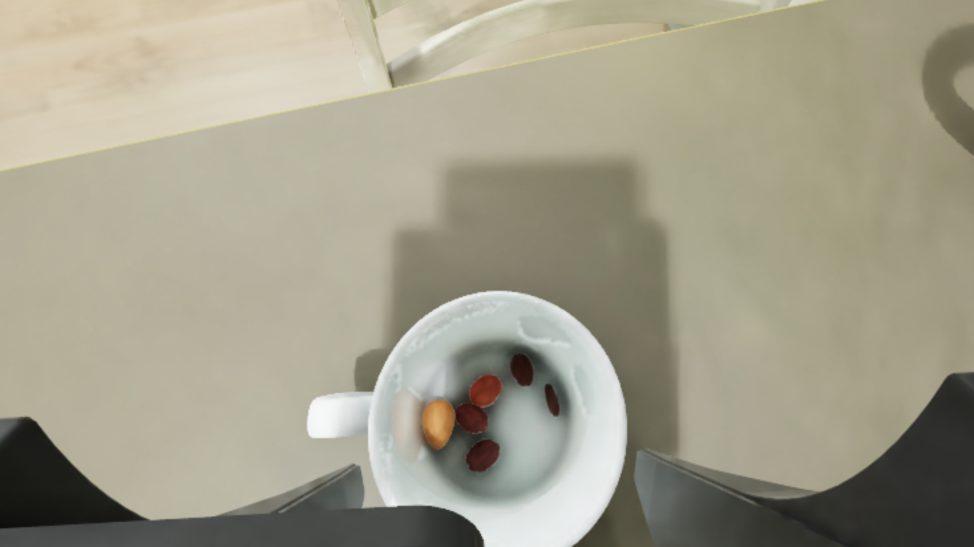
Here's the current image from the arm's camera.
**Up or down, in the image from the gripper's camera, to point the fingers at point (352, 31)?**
up

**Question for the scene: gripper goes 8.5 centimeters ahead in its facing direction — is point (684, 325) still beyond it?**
yes

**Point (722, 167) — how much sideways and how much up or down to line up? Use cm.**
right by 13.3 centimeters, then up by 2.0 centimeters

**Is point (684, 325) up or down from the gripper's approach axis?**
down

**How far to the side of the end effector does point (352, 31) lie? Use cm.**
left by 11.0 centimeters

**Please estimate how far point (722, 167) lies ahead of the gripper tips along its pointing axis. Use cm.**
approx. 17.6 centimeters

